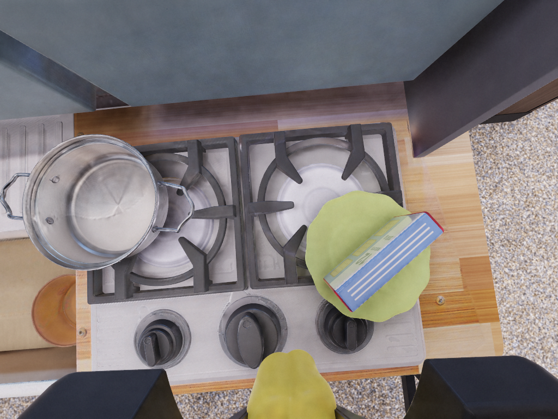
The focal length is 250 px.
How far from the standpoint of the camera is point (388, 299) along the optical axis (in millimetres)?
189

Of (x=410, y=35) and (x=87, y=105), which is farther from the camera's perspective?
(x=87, y=105)

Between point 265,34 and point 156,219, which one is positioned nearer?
point 265,34

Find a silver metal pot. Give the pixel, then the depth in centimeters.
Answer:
[114,215], 20.6 centimeters

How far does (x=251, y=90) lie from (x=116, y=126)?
0.15m

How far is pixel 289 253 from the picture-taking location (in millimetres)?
201

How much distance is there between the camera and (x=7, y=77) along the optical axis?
14.2cm

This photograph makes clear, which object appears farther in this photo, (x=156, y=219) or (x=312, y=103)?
(x=312, y=103)

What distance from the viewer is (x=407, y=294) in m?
0.19

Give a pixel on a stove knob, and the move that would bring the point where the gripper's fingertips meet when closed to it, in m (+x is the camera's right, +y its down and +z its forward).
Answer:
(264, 335), offset (-0.018, -0.004, 0.071)

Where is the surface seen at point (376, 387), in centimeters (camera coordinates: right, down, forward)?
(28.1, 51.5, 71.5)

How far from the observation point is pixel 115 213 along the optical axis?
206 millimetres

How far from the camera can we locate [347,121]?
0.24 m

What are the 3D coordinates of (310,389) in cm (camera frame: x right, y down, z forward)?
(1.4, 8.3, 11.4)

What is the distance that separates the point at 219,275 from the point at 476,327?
235 millimetres

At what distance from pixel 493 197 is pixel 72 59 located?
99.1 cm

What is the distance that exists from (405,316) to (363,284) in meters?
0.10

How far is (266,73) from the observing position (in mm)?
167

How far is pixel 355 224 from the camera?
198 millimetres
